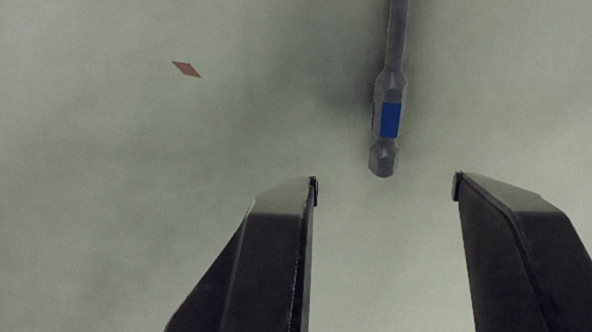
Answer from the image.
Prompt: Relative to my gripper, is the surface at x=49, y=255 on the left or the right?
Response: left

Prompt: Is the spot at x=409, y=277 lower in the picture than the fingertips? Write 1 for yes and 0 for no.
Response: 1

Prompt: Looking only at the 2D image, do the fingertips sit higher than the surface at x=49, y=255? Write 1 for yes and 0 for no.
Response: 1

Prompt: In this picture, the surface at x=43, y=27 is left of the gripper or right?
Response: left

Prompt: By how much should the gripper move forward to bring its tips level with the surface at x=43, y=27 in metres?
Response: 0.023 meters

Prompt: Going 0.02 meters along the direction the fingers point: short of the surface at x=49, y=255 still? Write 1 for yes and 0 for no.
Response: 1

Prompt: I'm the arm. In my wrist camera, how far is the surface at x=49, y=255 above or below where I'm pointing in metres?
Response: 0.049 meters down

